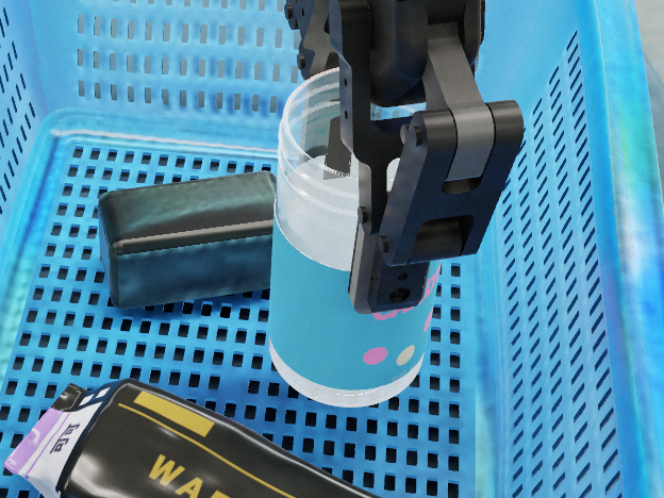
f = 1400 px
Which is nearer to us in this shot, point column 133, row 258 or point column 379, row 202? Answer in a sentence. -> Weighing point column 133, row 258 against point column 379, row 202 for camera distance, the nearer is point column 379, row 202.
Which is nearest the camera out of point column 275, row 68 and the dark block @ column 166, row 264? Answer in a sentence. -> Of point column 275, row 68 and the dark block @ column 166, row 264, nearest the camera position is the dark block @ column 166, row 264.
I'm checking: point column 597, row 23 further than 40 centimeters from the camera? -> yes
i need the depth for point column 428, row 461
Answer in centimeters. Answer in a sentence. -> From the viewpoint of this photo, point column 428, row 461 is 50.7 centimeters away.
